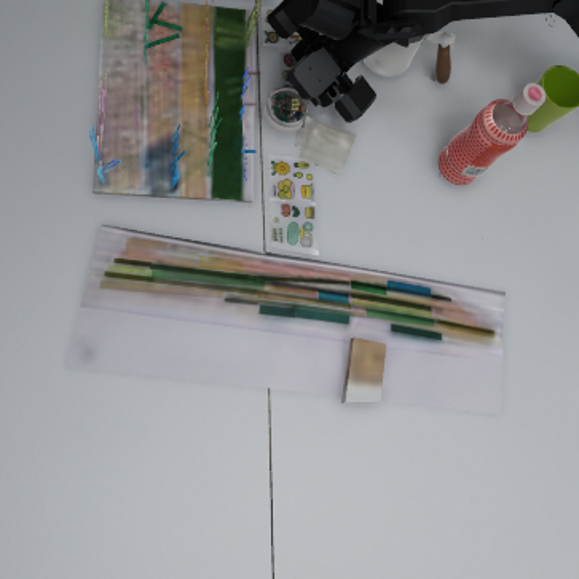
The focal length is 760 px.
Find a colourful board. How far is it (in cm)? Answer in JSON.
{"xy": [187, 122], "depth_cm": 107.3}
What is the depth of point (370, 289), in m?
1.063
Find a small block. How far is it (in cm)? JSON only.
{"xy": [358, 391], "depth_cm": 100.9}
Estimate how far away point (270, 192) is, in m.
1.079
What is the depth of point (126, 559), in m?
0.927
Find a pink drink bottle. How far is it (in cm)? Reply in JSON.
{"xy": [492, 128], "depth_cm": 99.6}
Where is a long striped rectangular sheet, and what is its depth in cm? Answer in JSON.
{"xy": [128, 302], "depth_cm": 99.9}
